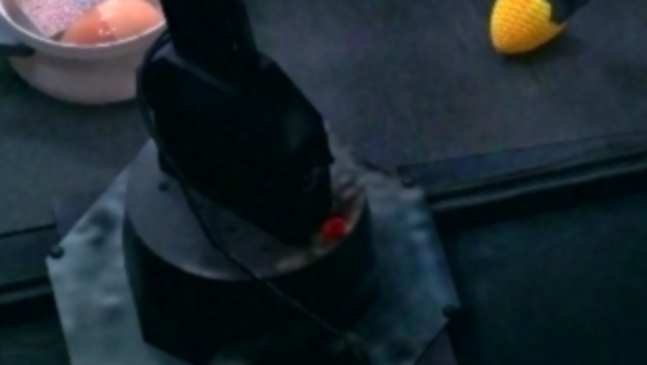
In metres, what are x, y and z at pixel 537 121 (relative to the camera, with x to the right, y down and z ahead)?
(0.117, -0.033, 2.586)

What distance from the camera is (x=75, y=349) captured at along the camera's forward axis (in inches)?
96.83

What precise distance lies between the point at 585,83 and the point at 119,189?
10.60 inches

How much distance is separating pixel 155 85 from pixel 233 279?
0.105 metres

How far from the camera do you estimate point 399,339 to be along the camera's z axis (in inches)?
96.69

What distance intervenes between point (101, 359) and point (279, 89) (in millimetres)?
201

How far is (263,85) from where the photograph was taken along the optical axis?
2.336 m

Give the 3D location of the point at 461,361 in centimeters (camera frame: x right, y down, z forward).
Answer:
(7.2, 9.4, 247.8)

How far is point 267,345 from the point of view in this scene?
94.41 inches

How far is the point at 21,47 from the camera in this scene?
8.456 feet

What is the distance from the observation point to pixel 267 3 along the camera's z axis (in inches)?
104.46

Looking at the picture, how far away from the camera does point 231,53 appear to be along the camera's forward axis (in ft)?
7.585

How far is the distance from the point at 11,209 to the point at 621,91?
34.0cm

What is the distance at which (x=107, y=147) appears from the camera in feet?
8.484

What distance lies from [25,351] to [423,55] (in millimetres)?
294

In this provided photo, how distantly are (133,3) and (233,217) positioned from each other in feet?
0.719

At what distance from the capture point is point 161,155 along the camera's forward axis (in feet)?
7.977

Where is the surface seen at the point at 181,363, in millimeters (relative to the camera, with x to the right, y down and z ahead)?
(-73, 94, 2451)
